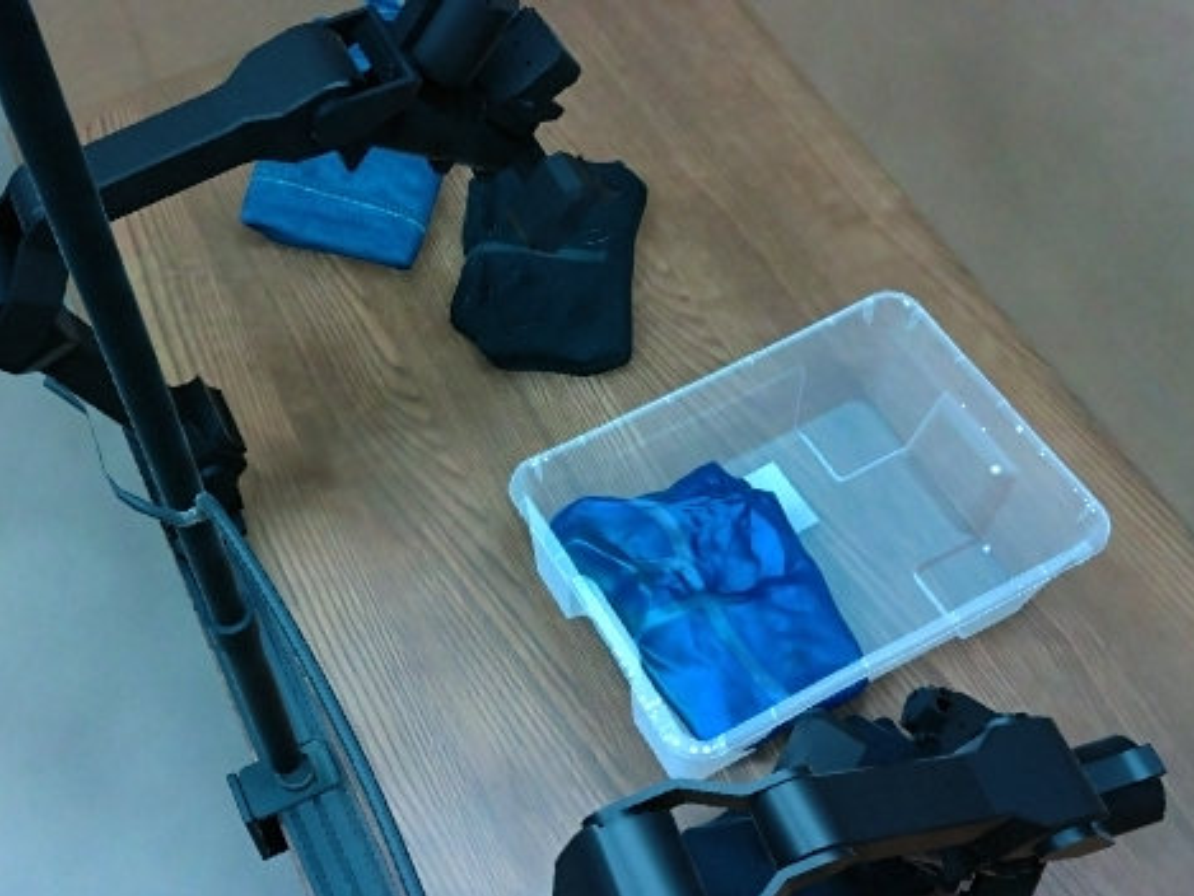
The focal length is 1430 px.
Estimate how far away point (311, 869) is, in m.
1.094
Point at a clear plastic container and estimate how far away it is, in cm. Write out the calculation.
Pixel: (968, 505)
Endpoints: (598, 628), (1012, 407)
Size in the image = √((1012 - 598)² + (628 - 407)²) = 469 px
True size ≈ 37.9 cm
Distance from the camera = focal length × true size / size in the image = 1430 × 37.9 / 469 = 115.6 cm
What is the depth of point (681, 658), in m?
1.132
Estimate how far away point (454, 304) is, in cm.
137.9
